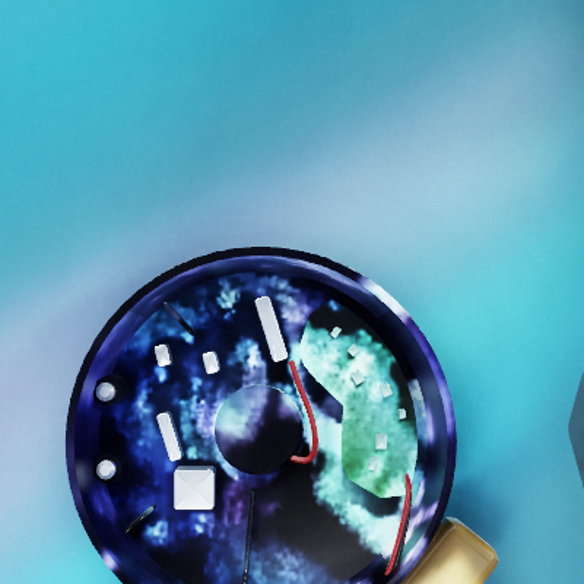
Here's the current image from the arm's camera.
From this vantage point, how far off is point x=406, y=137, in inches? 6.6 inches
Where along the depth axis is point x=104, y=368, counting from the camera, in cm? 15.5 centimetres
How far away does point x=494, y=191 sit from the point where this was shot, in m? 0.166 metres
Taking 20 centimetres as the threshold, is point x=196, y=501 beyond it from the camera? nope
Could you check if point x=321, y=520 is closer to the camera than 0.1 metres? nope
